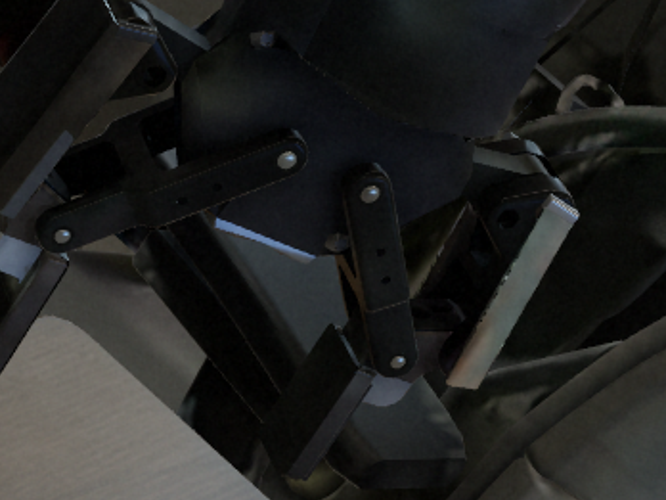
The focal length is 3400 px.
From the camera's viewpoint, is the point at column 621, row 474 closer in than the point at column 37, row 449?
Options: Yes | No
No

Estimate how far from the lens the point at column 255, row 253 is.
Options: 4.58 m | 1.75 m | 2.83 m
1.75 m

How far is it from the point at column 255, row 253 over to the point at column 387, row 472?
Options: 0.57 m | 0.29 m | 0.07 m | 0.15 m
0.15 m

Quick check: how far is the point at column 73, row 477 from the point at column 217, row 378?
Options: 0.40 m | 1.59 m | 0.80 m
0.40 m

distance from camera to the point at column 73, row 477?
Options: 5.97 m | 2.21 m | 1.35 m | 3.63 m
1.35 m

What distance is the point at column 387, row 472 from the camera at?
Options: 1.67 m | 3.13 m | 10.94 m | 5.85 m
1.67 m

